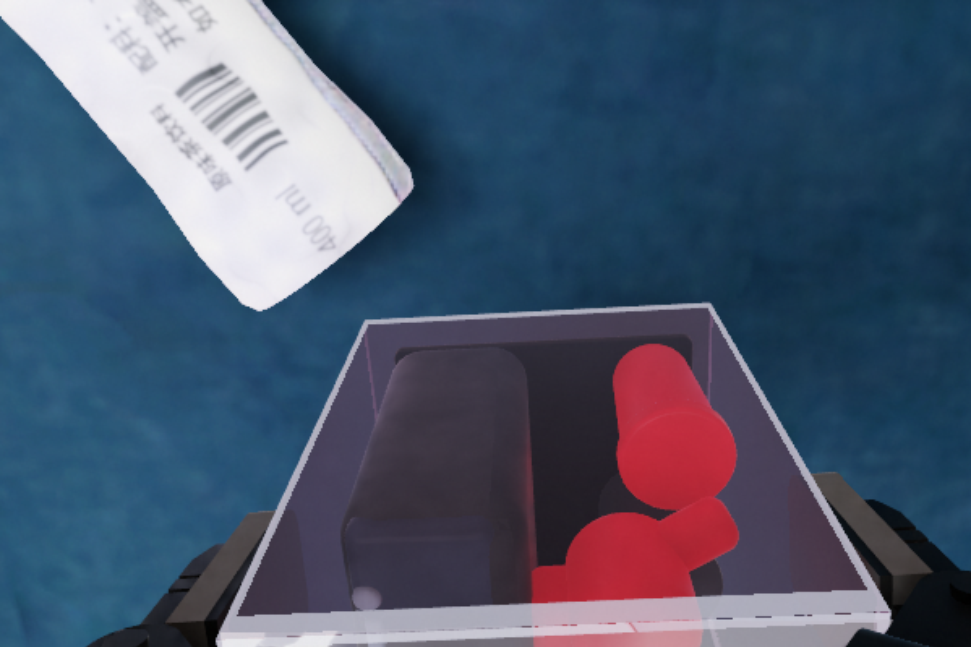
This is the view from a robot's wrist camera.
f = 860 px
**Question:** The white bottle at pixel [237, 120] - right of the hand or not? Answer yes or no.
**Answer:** no

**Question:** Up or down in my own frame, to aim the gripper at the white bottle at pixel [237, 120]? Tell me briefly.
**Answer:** You'd move up.

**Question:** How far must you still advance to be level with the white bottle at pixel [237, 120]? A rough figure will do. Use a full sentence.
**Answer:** Depth-wise, along the approach, the white bottle at pixel [237, 120] lies in front of the fingers by 0.09 m.

